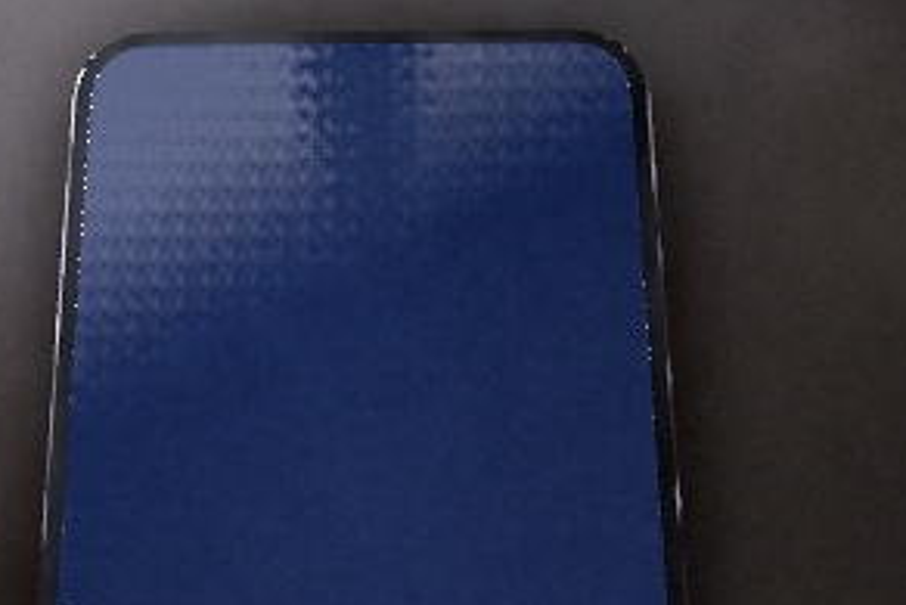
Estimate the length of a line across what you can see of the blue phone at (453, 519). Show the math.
Physical size ≈ 7.4 cm
Opposite edges: (44, 519), (682, 519)
Apparent size = 682 − 44 = 638 px
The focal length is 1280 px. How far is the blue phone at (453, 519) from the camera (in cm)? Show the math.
Distance = focal length × physical size / apparent size = 1280 × 7.4 / 638 = 14.8 cm
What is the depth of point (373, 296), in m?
0.155
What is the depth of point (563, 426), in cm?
15.0
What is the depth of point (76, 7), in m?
0.177
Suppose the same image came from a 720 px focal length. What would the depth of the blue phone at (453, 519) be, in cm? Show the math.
Distance = focal length × physical size / apparent size = 720 × 7.4 / 638 = 8.4 cm
